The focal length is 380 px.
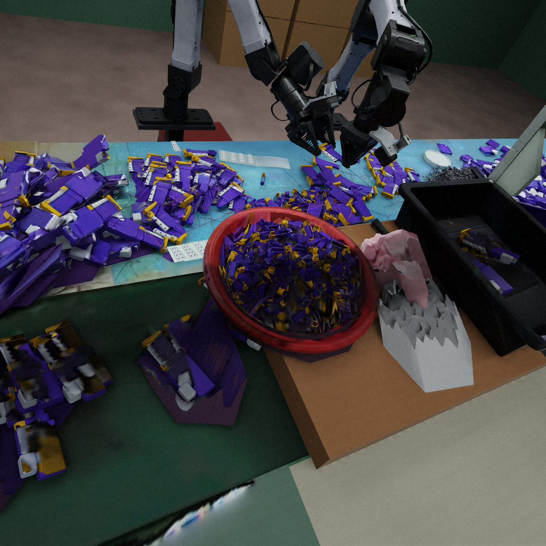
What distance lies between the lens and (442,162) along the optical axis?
1278mm

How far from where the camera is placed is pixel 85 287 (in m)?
0.655

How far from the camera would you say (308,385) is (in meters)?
0.575

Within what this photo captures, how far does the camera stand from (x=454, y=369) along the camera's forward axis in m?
0.645

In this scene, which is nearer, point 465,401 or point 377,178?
point 465,401

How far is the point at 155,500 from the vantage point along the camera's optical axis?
19.18 inches

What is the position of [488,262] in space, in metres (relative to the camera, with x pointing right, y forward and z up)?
(0.474, 0.829, 0.023)

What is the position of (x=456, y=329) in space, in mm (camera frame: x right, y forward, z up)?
(330, 676, -101)

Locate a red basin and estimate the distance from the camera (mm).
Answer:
[249, 328], 569 mm

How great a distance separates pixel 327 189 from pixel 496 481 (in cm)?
73.7

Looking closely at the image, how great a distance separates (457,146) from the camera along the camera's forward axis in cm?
142.4

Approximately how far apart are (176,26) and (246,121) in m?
1.870

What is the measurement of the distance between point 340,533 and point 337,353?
24.6 centimetres

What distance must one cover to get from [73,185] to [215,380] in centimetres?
42.8

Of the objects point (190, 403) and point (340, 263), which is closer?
point (190, 403)

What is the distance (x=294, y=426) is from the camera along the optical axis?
0.593 metres

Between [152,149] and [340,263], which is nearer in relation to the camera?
[340,263]

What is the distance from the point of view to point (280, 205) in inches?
35.91
